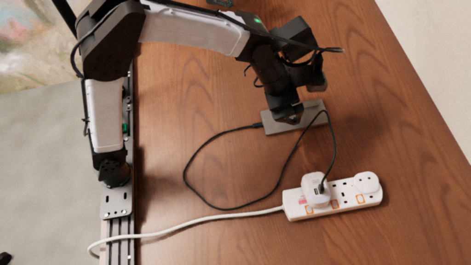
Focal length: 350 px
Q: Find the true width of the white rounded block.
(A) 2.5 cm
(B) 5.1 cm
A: (B) 5.1 cm
